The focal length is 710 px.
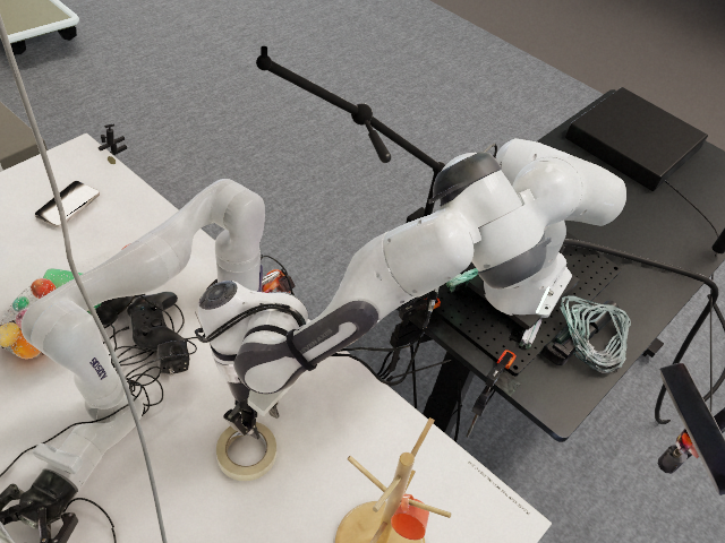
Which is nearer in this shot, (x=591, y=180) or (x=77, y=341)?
(x=77, y=341)

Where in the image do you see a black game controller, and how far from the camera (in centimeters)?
(153, 329), 149.6 centimeters

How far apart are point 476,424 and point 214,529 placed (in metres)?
1.218

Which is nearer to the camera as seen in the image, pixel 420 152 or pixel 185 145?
pixel 420 152

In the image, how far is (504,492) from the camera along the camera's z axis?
4.556ft

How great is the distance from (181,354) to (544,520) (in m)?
0.789

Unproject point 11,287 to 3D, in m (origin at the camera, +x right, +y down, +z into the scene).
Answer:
(-0.792, 0.037, 1.601)

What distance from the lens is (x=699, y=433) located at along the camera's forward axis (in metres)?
0.862

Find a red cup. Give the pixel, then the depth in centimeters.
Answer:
[417, 520], 116.8 centimeters

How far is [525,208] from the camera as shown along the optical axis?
1.073 meters

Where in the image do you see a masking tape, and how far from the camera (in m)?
(222, 453), 1.361 m

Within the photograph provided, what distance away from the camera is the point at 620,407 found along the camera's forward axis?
7.937 feet

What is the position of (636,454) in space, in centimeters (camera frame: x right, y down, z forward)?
(89.1, 59.5, 230.7)

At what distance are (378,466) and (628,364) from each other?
0.607 m

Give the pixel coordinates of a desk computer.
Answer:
[648,129]

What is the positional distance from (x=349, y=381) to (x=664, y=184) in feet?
3.642

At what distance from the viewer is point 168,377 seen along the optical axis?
1487 mm

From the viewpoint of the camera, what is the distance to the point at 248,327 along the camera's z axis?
1162mm

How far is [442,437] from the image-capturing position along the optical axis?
1456 mm

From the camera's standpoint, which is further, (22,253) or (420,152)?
(22,253)

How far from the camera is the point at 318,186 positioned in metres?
3.011
